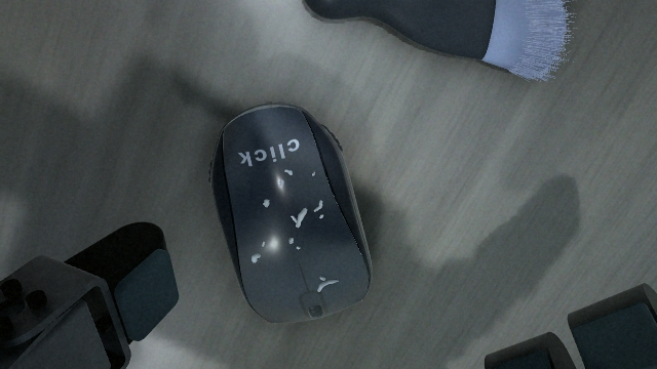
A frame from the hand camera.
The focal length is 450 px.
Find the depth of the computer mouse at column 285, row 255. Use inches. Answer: 6.6 inches.
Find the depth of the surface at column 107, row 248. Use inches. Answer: 4.9 inches.
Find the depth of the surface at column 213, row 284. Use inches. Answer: 8.2 inches.
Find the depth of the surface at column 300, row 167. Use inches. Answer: 6.3 inches.
